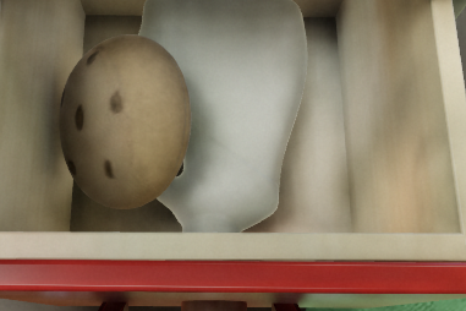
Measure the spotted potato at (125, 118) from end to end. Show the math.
Actual size ≈ 5.2 cm
Opposite edges: (125, 34), (125, 209)
Size in pixels = 209 - 34 = 175 px
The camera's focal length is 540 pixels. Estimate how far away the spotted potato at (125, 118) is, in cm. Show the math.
Depth = focal length * actual size / size in pixels = 540 * 5.2 / 175 = 16.0 cm
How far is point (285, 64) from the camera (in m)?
0.183
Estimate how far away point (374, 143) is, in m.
0.172
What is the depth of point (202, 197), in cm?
17.7
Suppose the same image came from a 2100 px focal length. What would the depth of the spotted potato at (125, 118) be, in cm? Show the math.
Depth = focal length * actual size / size in pixels = 2100 * 5.2 / 175 = 62.4 cm
